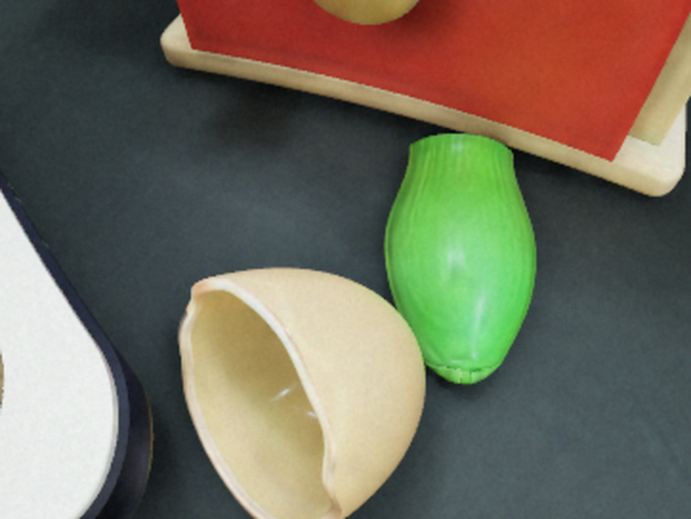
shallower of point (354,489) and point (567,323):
point (354,489)
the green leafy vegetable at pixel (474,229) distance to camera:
11.0 centimeters
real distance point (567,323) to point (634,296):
1.9 centimeters
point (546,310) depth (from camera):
11.3 centimeters
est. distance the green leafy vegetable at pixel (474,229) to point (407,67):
4.1 centimeters
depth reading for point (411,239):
11.4 centimeters
